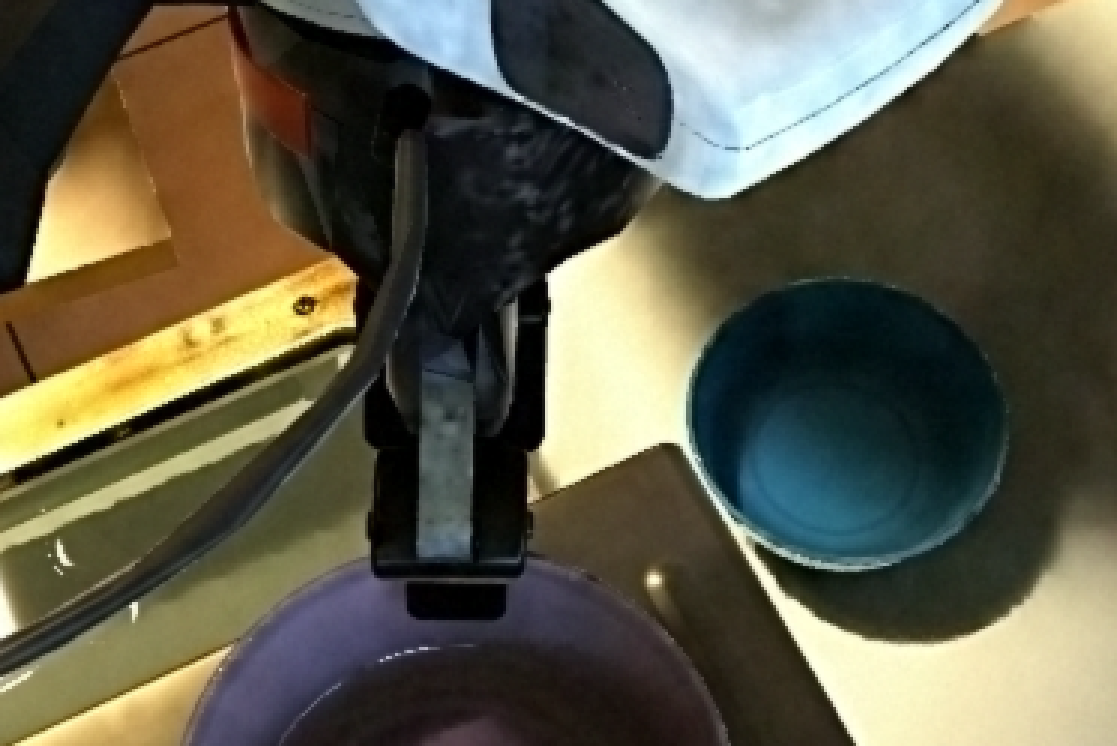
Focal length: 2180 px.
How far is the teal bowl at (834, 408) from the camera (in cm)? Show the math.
True size ≈ 11.3 cm
Edges: (701, 470), (996, 371)
Apparent size = √((996 - 701)² + (470 - 371)²) = 311 px
Depth = focal length × true size / apparent size = 2180 × 11.3 / 311 = 79.2 cm
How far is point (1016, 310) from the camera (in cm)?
85.2
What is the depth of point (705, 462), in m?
0.782
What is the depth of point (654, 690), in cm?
46.8
